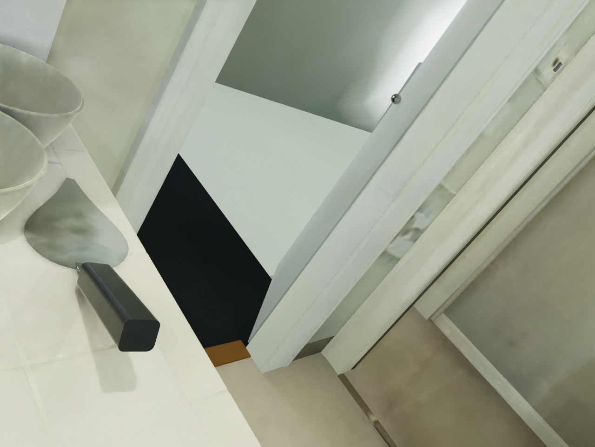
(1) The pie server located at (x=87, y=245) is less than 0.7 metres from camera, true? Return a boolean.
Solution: True
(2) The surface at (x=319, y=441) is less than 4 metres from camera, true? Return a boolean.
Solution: True
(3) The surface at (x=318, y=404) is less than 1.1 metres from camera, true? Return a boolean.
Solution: False
